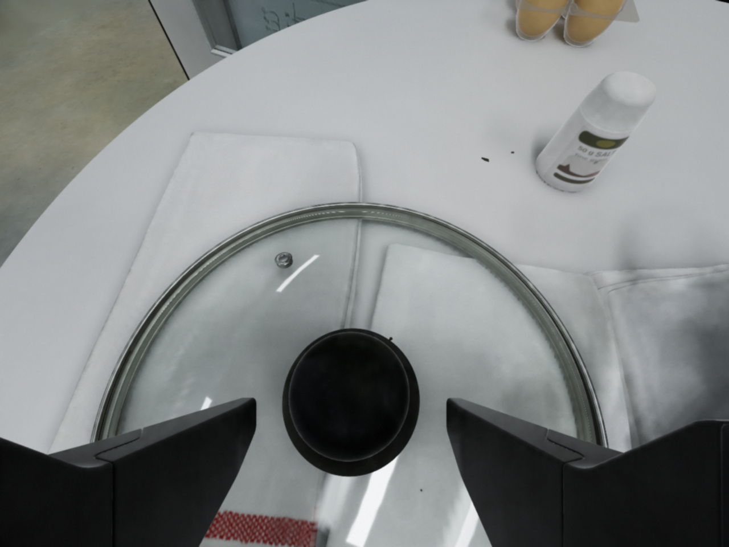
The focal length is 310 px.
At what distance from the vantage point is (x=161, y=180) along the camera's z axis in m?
0.24

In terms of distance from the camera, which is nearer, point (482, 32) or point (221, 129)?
point (221, 129)

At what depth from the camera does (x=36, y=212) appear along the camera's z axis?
42.72 inches

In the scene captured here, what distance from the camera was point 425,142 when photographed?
25.7 cm

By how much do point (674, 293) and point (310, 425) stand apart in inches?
9.22

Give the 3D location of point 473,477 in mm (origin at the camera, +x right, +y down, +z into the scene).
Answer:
(27, 50, 76)

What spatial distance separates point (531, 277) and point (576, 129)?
102 millimetres

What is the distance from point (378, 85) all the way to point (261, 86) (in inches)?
4.25

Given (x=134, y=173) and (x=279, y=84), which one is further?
(x=279, y=84)

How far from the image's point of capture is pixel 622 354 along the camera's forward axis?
0.18 metres

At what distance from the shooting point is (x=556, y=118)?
27.0cm

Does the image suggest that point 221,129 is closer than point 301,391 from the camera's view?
No

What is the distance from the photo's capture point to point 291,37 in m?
0.32

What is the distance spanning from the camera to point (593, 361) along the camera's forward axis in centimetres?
17.4

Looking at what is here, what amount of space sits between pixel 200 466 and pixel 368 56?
35.5 cm

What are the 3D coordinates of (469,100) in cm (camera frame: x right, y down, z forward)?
(9.5, -15.6, 28.0)

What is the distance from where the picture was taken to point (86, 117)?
4.262 ft
